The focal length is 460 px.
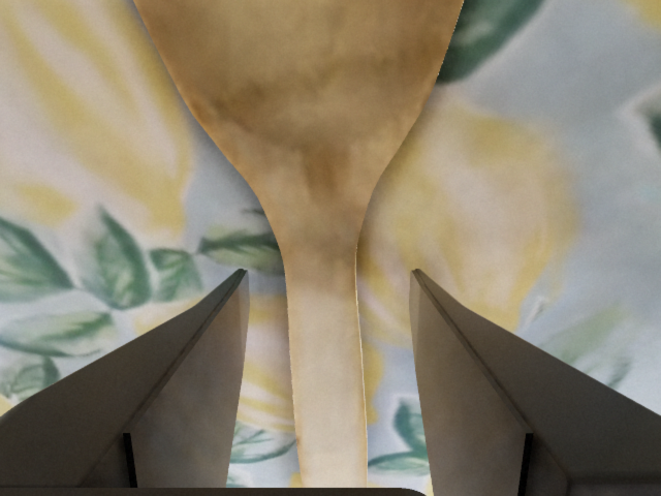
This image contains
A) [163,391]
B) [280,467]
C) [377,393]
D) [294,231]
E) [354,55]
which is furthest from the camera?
[280,467]

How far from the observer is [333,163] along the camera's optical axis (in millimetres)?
104

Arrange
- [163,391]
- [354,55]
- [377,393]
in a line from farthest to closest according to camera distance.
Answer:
[377,393]
[354,55]
[163,391]

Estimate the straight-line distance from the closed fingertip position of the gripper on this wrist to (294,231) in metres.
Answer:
0.02

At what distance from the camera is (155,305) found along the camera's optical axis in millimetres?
141

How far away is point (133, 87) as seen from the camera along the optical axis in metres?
0.10

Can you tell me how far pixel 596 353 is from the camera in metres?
0.15

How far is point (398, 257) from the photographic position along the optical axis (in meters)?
0.13

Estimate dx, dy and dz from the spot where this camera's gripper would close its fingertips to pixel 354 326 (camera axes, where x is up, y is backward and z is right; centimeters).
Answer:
(-1.1, -0.4, 0.7)

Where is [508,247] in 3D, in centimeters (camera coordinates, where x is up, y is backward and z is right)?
(0.0, -12.5, 4.9)

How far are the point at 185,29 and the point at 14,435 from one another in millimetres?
73

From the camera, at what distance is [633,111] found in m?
0.10

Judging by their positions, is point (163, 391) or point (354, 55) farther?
point (354, 55)

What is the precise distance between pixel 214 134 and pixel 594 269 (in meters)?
0.11

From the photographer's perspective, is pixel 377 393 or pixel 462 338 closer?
pixel 462 338

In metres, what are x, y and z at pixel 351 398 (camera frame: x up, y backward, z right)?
(-0.050, -0.153, 0.007)

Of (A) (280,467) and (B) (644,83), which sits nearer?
(B) (644,83)

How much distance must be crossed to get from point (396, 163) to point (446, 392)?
2.12 inches

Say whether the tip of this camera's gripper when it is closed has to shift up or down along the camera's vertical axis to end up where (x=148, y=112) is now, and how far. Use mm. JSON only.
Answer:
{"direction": "up", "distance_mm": 43}

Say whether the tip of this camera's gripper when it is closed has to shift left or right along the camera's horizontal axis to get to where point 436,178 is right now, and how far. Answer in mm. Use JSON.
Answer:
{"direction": "right", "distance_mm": 27}

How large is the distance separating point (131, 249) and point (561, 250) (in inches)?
4.71

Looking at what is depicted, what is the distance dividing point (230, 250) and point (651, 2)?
0.11m

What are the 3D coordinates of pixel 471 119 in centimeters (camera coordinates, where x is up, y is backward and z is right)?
(3.0, -10.5, 3.2)

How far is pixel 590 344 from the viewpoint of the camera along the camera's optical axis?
0.483 feet

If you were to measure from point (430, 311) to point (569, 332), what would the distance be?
0.07 metres

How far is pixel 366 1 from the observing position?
3.38 inches

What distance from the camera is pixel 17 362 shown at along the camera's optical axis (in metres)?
0.16
